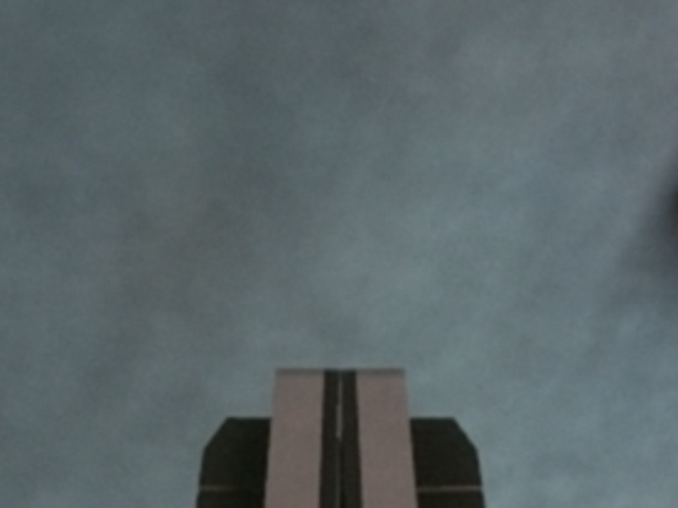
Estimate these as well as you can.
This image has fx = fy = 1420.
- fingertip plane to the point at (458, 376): 5 cm
